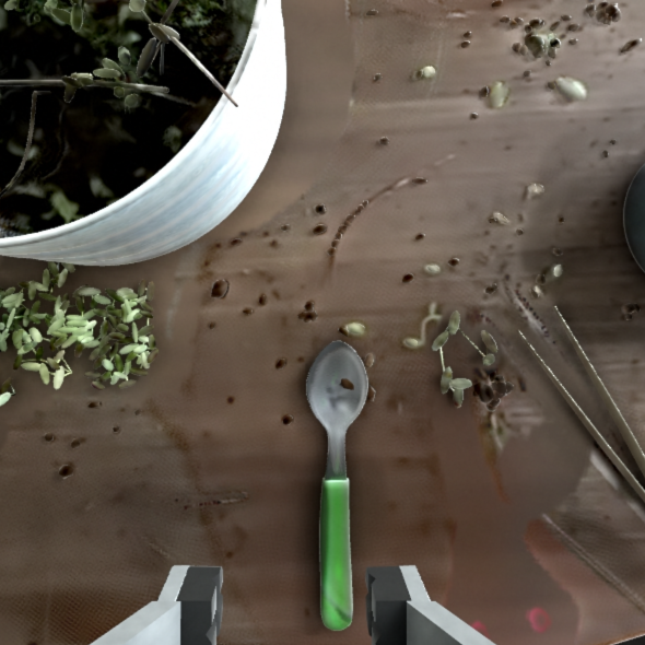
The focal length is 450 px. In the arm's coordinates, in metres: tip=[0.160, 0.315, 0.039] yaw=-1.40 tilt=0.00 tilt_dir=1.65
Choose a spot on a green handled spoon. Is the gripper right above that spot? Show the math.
Green handled spoon: at (329, 401)
Where the gripper would land: (296, 467)
Error right in the picture ≈ 0.016 m
Error up in the picture ≈ 0.034 m
Picture right, in the arm's axes = (cos(yaw), sin(yaw)) = (cos(-1.40), sin(-1.40)) = (0.170, -0.985)
Picture up, in the arm's axes = (-sin(yaw), cos(yaw)) = (0.985, 0.170)
Move = error right * picture right + error up * picture up = 0.016 * (0.170, -0.985) + 0.034 * (0.985, 0.170) = (0.036, -0.010) m
Target = tip + move = (0.160, 0.315) + (0.036, -0.010) = (0.196, 0.305) m
Length of the move = sqrt(0.036^2 + (-0.010)^2) = 0.037 m
Lined up (within 0.02 m)? 0.037 >= 0.02, so no
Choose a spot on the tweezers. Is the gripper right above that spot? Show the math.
Tweezers: at (618, 418)
Where the gripper would land: (296, 467)
Error right in the picture ≈ 0.153 m
Error up in the picture ≈ 0.027 m
Picture right, in the arm's axes = (cos(yaw), sin(yaw)) = (cos(-1.40), sin(-1.40)) = (0.170, -0.985)
Picture up, in the arm's axes = (-sin(yaw), cos(yaw)) = (0.985, 0.170)
Move = error right * picture right + error up * picture up = 0.153 * (0.170, -0.985) + 0.027 * (0.985, 0.170) = (0.053, -0.146) m
Target = tip + move = (0.160, 0.315) + (0.053, -0.146) = (0.213, 0.169) m
Length of the move = sqrt(0.053^2 + (-0.146)^2) = 0.155 m
Lined up (within 0.02 m)? 0.155 >= 0.02, so no
